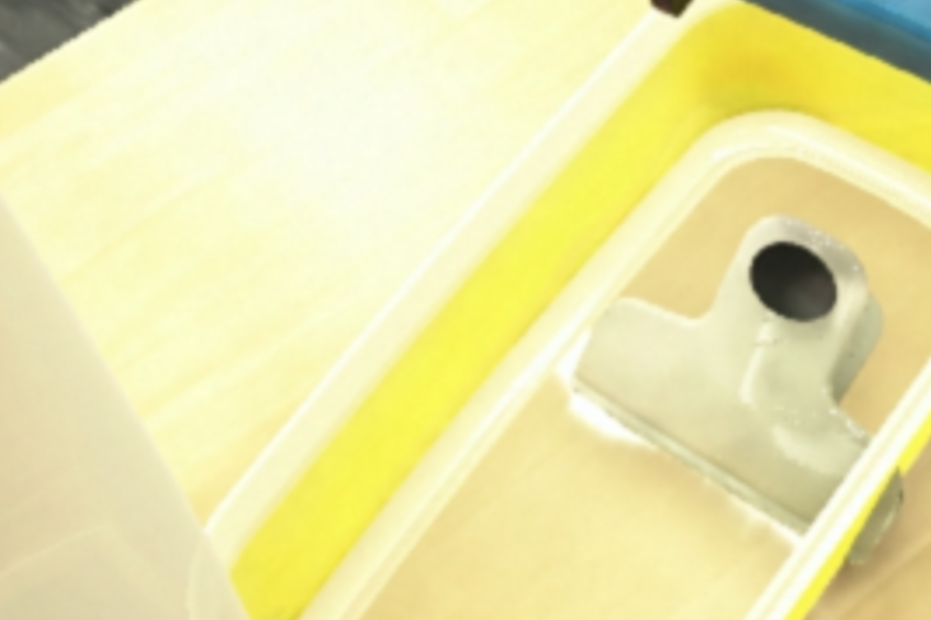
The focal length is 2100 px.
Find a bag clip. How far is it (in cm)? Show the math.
Location: (691, 401)
Endpoints: (682, 465), (825, 234)
Apparent size = sqrt((825 - 682)**2 + (465 - 234)**2) = 272 px
Actual size ~ 6.9 cm
Depth = focal length * actual size / apparent size = 2100 * 6.9 / 272 = 53.3 cm
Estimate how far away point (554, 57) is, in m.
0.623
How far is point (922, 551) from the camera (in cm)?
52.5
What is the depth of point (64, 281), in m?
0.589
